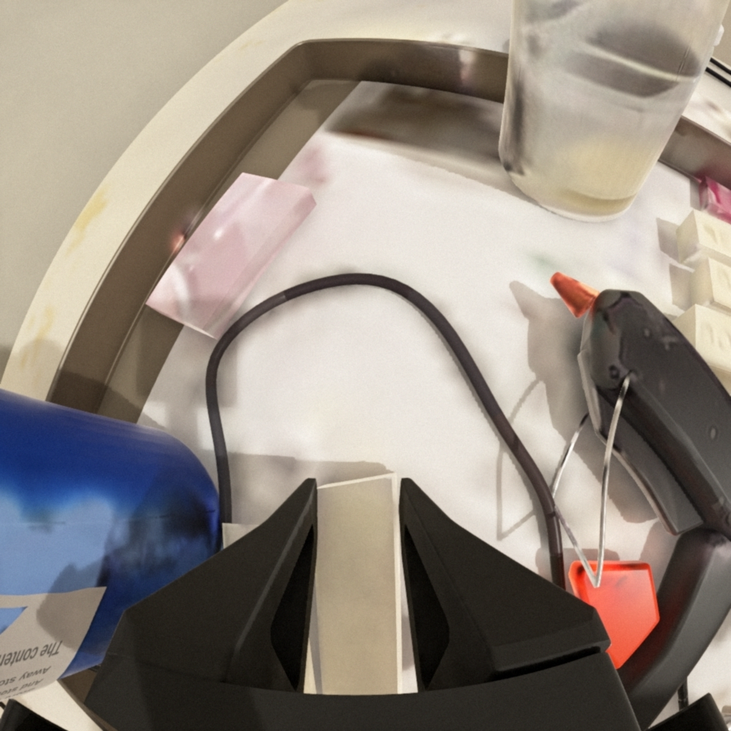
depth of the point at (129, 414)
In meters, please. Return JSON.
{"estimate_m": 0.155}
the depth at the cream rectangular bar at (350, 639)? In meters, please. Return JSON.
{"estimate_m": 0.095}
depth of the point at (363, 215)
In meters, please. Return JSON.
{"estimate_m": 0.156}
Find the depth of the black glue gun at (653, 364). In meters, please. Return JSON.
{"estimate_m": 0.090}
